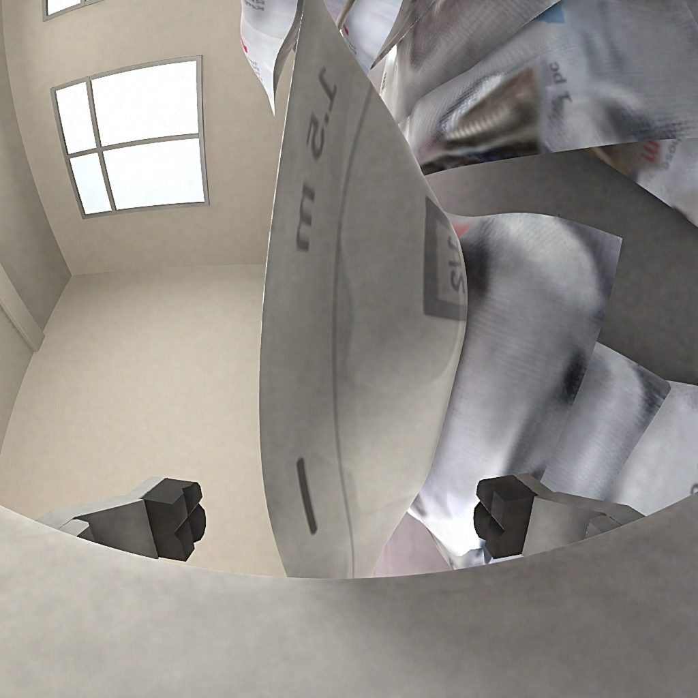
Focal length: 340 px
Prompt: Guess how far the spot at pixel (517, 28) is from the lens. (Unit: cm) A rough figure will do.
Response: Around 8 cm.

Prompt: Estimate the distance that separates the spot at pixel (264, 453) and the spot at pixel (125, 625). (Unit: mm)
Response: Around 34 mm.

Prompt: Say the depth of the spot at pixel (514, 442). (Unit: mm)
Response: Around 97 mm.

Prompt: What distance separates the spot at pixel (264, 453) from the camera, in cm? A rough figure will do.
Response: Around 5 cm.

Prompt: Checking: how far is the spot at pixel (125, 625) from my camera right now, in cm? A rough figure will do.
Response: Around 2 cm.

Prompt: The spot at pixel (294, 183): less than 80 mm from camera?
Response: Yes.

